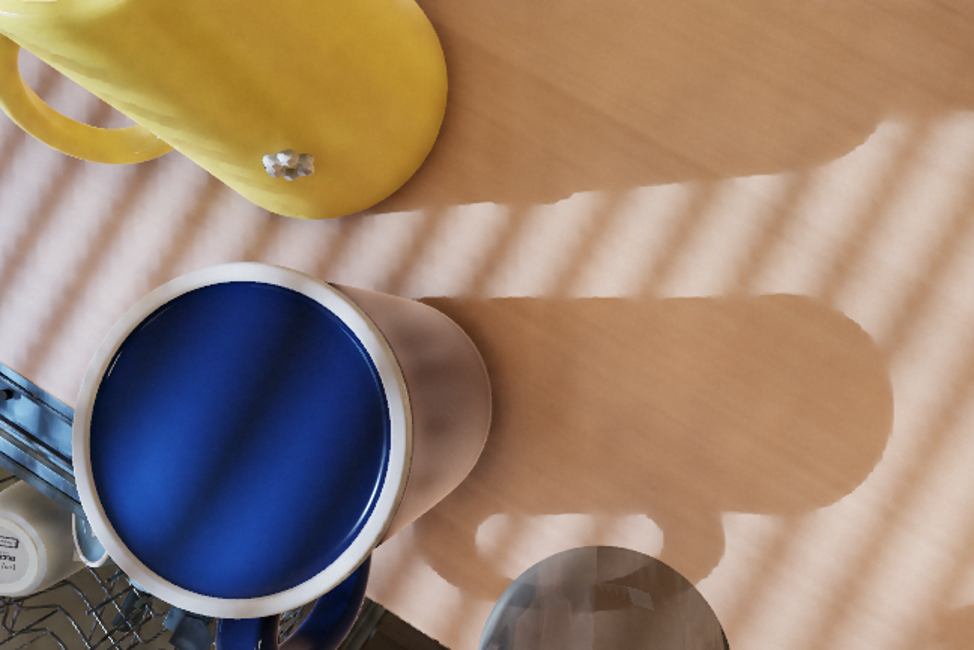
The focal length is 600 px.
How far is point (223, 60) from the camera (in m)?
0.15
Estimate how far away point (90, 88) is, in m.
0.15
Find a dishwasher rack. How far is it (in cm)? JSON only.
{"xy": [130, 611], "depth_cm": 60.4}
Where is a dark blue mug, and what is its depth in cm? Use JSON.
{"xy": [193, 446], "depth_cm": 14.4}
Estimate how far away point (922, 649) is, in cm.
21.7
